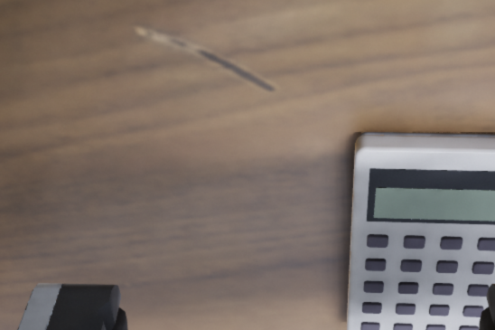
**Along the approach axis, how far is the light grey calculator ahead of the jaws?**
5.3cm in the pointing direction.

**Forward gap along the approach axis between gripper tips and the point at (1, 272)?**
7.2cm or so.

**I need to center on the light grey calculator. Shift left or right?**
Easy: right.

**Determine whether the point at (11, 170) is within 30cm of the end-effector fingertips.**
yep

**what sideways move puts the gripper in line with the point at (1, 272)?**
Maybe 10.2cm left.

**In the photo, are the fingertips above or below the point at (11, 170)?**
The fingertips appear below the point at (11, 170) in the photo.

